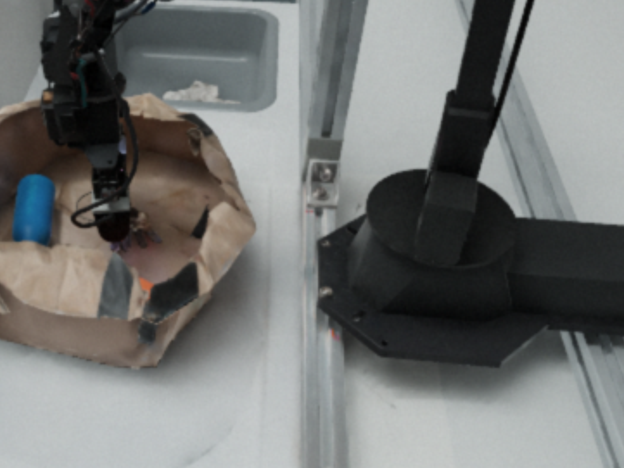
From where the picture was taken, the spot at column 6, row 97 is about 708 mm away.
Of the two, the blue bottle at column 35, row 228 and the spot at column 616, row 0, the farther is the spot at column 616, row 0.
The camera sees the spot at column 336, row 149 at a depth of 668 mm.
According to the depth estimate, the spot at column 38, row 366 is 523 mm from the camera.
